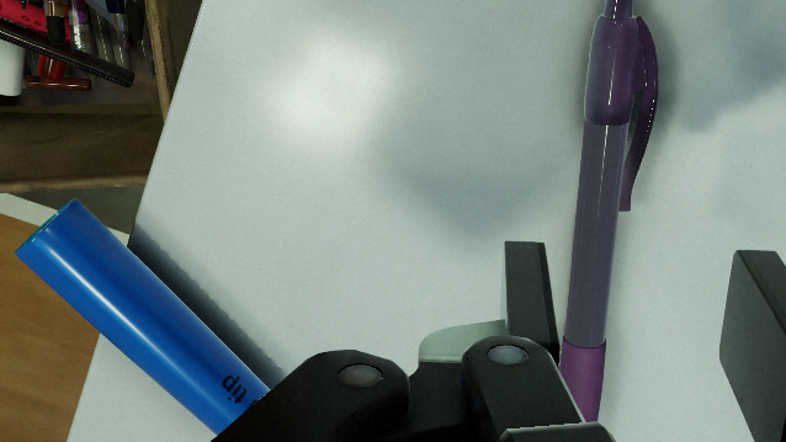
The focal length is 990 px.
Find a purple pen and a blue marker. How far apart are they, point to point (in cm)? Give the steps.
Purple pen: pixel (605, 192), depth ≈ 23.0 cm
Blue marker: pixel (137, 309), depth ≈ 22.9 cm
Offset across the image ≈ 11.2 cm
Depth offset = 23.0 − 22.9 = 0.1 cm
Total distance = √(offset across the image² + depth offset²) = √(11.2² + 0.1²) = 11.2 cm
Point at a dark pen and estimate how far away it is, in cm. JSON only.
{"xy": [30, 42], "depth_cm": 44.6}
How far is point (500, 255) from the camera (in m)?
0.248
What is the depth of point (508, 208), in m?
0.242
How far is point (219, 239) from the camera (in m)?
0.243
